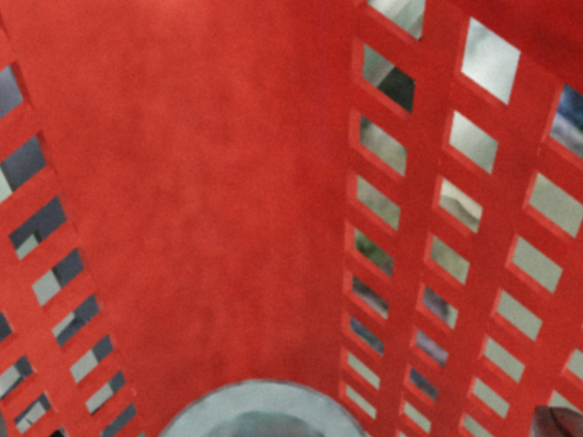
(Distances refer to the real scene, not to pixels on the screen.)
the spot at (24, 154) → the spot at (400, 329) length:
0.08 metres
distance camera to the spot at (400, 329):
0.11 metres
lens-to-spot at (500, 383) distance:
0.10 metres
